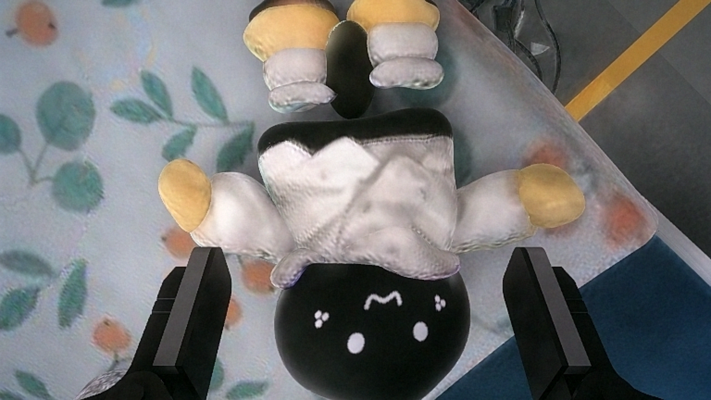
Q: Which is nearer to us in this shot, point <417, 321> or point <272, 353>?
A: Point <417, 321>
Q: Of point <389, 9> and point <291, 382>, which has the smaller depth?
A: Point <389, 9>
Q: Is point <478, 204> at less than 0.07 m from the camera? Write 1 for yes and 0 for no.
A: 0
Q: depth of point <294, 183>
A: 0.163 m
